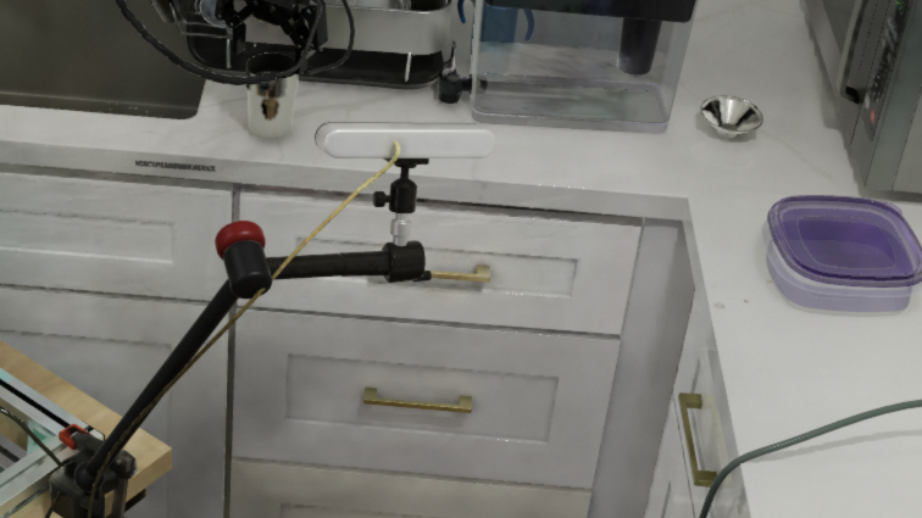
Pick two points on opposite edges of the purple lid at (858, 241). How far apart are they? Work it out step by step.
Physical size ~ 16.7 cm
Opposite edges: (773, 241), (918, 241)
Size in the image = 918 - 773 = 145 px
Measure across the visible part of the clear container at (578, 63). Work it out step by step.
Physical size ~ 27.5 cm
Opposite edges: (474, 20), (682, 62)
Size in the image = sqrt((682 - 474)**2 + (62 - 20)**2) = 212 px
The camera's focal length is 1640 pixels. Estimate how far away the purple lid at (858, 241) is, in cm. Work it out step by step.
Depth = focal length * physical size / size in the image = 1640 * 16.7 / 145 = 188.9 cm
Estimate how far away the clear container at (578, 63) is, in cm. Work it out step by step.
Depth = focal length * physical size / size in the image = 1640 * 27.5 / 212 = 212.7 cm
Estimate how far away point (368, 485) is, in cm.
239.1
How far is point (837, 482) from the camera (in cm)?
164.9
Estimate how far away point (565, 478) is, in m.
2.358
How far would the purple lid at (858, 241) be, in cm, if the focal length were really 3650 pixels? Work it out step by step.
Depth = focal length * physical size / size in the image = 3650 * 16.7 / 145 = 420.4 cm
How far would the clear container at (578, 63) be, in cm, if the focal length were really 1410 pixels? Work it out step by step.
Depth = focal length * physical size / size in the image = 1410 * 27.5 / 212 = 182.9 cm
